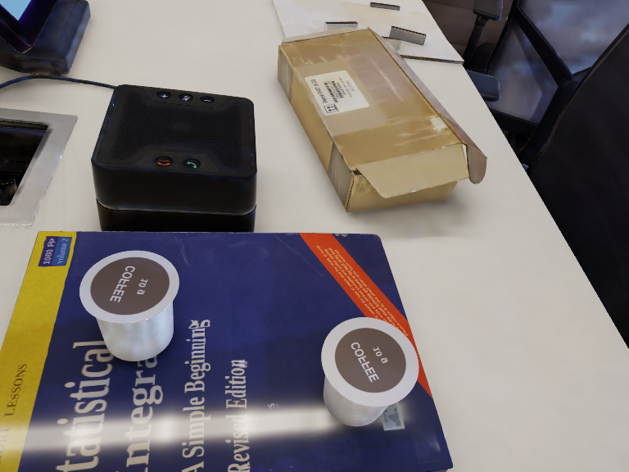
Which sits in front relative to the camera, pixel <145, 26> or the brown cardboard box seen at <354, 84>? brown cardboard box seen at <354, 84>
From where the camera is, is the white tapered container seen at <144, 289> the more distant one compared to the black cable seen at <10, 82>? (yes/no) No
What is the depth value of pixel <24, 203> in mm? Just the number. 411
